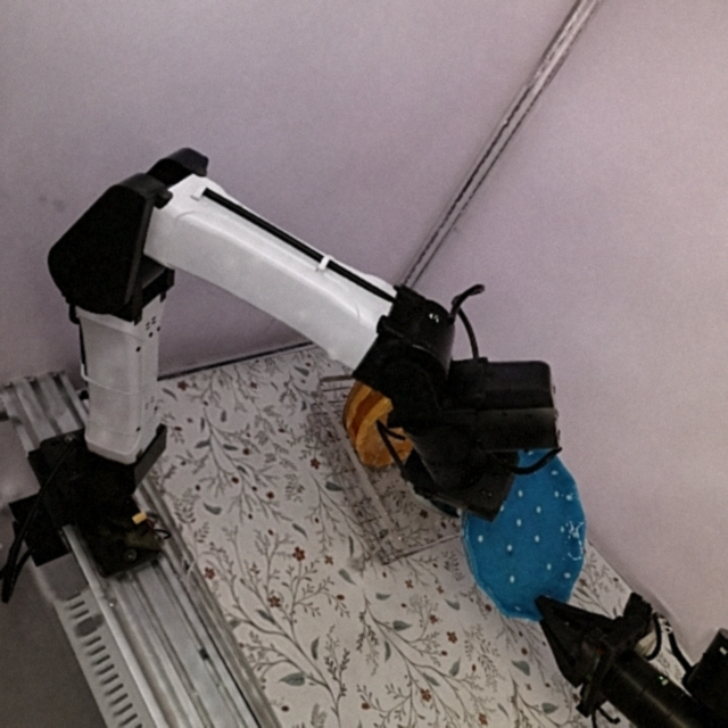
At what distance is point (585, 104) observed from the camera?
92.6cm

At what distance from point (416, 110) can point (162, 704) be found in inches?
34.11

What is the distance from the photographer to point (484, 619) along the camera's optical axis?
824 mm

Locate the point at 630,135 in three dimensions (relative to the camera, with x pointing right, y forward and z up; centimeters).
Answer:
(44.6, 89.1, 38.1)

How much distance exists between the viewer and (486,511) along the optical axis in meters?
0.500

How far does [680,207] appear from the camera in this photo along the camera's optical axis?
865mm

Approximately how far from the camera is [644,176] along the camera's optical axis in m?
0.890

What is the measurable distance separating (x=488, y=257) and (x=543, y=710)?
2.619 ft

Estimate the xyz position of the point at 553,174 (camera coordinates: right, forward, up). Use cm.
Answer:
(35.1, 98.8, 35.1)

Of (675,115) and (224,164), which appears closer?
(224,164)

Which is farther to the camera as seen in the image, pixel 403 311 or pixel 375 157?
pixel 375 157

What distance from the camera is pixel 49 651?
1.829 ft

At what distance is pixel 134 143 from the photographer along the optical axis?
598 mm

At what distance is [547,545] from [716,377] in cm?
47.8

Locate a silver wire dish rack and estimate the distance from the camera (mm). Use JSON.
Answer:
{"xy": [332, 416], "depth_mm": 820}

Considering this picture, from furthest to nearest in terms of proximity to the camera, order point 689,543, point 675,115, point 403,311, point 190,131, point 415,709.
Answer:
point 689,543
point 675,115
point 415,709
point 190,131
point 403,311

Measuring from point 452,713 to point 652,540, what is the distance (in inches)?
21.44

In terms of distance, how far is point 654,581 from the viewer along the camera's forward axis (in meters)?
1.023
